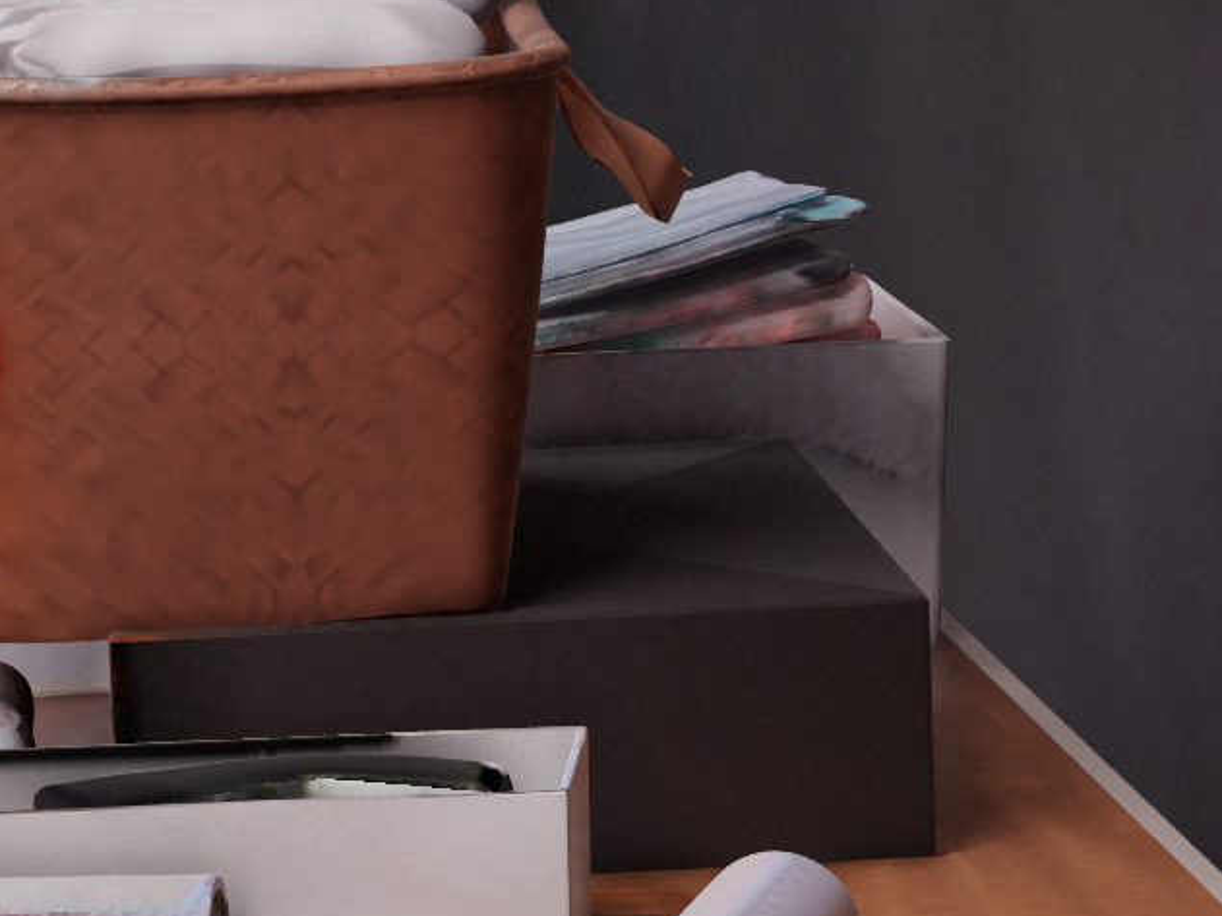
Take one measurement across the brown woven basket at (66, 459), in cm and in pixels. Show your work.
Physical size ≈ 17.3 cm
Edge pixels: (199, 76), (199, 626)
Apparent size = 626 − 76 = 550 px
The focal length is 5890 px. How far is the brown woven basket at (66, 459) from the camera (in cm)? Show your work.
Depth = focal length × physical size / apparent size = 5890 × 17.3 / 550 = 185.3 cm
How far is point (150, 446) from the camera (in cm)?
178.8
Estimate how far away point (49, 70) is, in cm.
177.9
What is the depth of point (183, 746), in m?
1.763
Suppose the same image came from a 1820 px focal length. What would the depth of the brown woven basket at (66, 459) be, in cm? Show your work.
Depth = focal length × physical size / apparent size = 1820 × 17.3 / 550 = 57.2 cm
